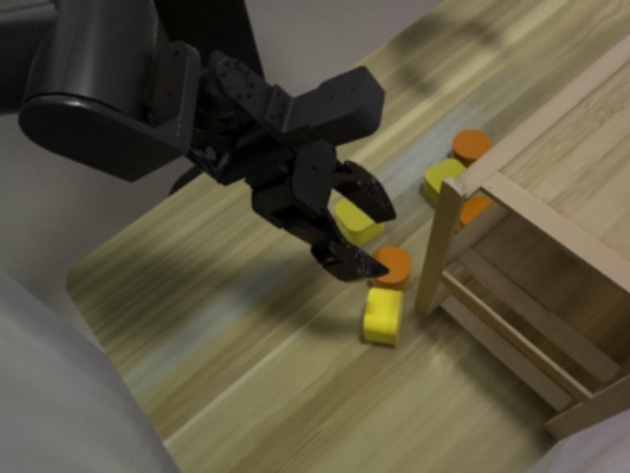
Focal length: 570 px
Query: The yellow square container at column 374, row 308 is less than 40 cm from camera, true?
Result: nope
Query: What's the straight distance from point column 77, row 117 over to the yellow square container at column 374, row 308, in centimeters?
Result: Looks like 40.6 cm.
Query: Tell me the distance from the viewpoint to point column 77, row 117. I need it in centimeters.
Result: About 35.9 cm.
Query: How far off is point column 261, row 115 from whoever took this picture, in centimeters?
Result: Looks like 44.5 cm.
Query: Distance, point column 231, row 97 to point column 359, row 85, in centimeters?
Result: Somewhere around 9.6 cm.
